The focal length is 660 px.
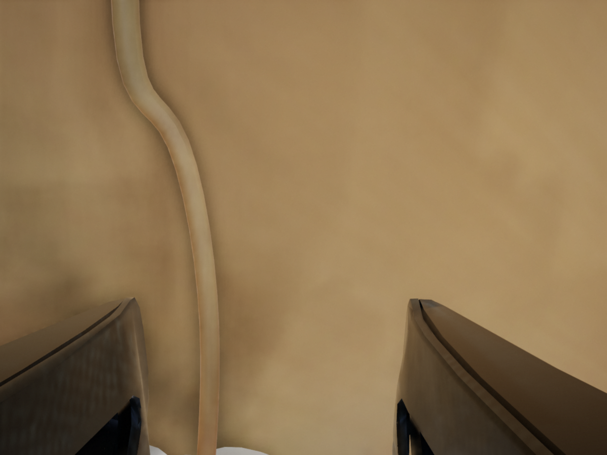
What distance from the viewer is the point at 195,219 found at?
8.7cm

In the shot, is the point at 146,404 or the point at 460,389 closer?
the point at 460,389

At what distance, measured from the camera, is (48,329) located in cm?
6.3

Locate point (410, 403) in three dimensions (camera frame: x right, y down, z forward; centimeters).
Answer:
(1.0, 1.7, 6.4)

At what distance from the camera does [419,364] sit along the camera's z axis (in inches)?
2.43

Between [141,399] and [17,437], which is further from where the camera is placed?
[141,399]

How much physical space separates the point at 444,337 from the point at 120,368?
0.105ft

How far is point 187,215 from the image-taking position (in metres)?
0.09

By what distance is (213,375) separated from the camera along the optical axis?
94 millimetres

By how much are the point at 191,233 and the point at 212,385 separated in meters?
0.02

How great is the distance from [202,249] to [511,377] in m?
0.05

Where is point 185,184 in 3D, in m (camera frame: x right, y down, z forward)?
(-0.015, -0.006, 0.085)

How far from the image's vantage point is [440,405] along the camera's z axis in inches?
2.11

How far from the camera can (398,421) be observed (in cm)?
7.1

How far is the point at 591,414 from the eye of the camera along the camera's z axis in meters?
0.04

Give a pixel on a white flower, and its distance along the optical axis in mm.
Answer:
(190,177), 85 mm

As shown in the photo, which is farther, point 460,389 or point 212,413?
point 212,413

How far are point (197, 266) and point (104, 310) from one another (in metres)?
0.02
